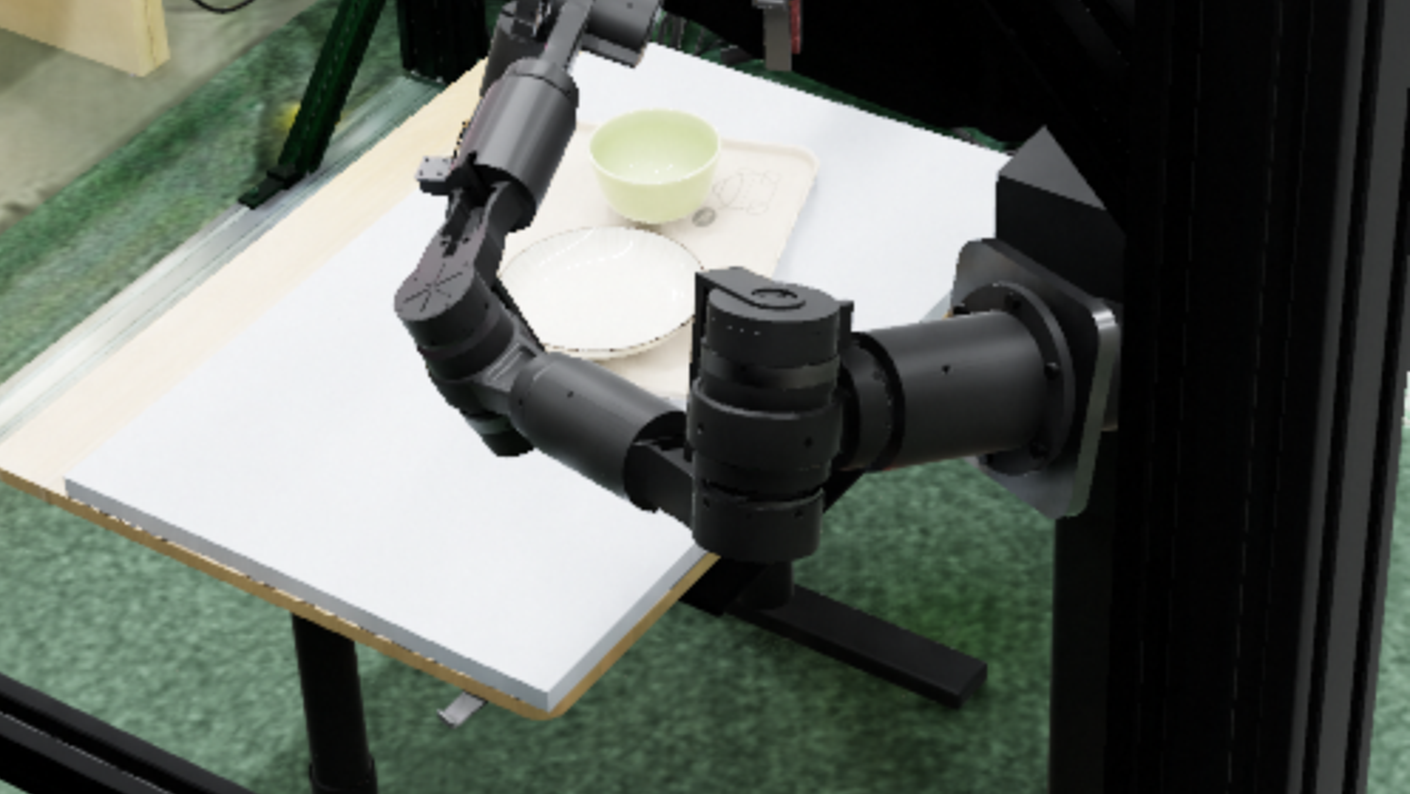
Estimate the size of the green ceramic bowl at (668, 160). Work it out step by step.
True size: about 11.3 cm
Edges: (590, 165), (717, 165)
Size in pixels = 717 - 590 = 127 px
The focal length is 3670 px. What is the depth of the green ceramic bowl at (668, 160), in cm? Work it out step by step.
Depth = focal length * true size / size in pixels = 3670 * 11.3 / 127 = 326.5 cm
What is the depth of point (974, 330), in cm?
241.2
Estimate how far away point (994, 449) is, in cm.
243.2
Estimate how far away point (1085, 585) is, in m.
2.77
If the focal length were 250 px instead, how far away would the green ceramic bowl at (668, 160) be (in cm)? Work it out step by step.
Depth = focal length * true size / size in pixels = 250 * 11.3 / 127 = 22.2 cm
